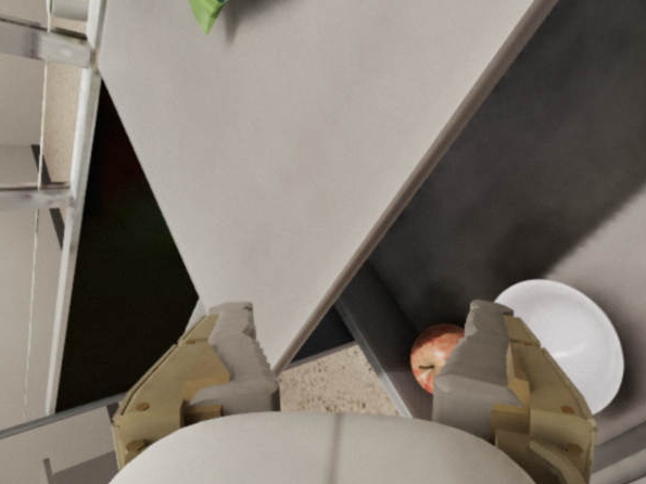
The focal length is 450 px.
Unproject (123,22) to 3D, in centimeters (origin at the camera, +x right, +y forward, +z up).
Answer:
(-27.1, 64.8, 30.4)

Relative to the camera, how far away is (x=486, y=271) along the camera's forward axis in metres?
0.490

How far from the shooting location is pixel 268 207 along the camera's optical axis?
40.5cm

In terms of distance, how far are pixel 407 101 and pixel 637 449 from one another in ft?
1.005

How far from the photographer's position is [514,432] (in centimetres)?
9.0

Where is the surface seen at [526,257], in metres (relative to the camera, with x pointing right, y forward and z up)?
(0.213, 0.451, -0.016)

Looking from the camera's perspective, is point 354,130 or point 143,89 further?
point 143,89

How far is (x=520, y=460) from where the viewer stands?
85mm

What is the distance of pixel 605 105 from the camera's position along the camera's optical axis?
1.234 feet

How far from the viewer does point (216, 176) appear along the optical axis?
477 millimetres

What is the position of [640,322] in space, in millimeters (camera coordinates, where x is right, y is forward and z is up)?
(281, 373, -72)

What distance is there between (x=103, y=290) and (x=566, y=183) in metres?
1.184

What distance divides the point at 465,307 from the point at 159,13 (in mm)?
500

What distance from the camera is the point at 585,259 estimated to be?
0.404 meters

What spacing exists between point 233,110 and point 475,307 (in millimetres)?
343

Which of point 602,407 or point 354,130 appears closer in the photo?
point 354,130

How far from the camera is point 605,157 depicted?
1.249ft

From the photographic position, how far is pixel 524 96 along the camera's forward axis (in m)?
0.433

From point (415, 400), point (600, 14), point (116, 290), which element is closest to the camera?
point (600, 14)

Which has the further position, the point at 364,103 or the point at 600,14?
the point at 600,14

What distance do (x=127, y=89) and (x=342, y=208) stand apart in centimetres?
48.1

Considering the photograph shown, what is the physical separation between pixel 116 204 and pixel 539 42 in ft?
3.011

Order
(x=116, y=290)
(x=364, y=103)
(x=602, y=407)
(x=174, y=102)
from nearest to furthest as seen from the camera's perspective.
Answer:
(x=364, y=103) → (x=602, y=407) → (x=174, y=102) → (x=116, y=290)
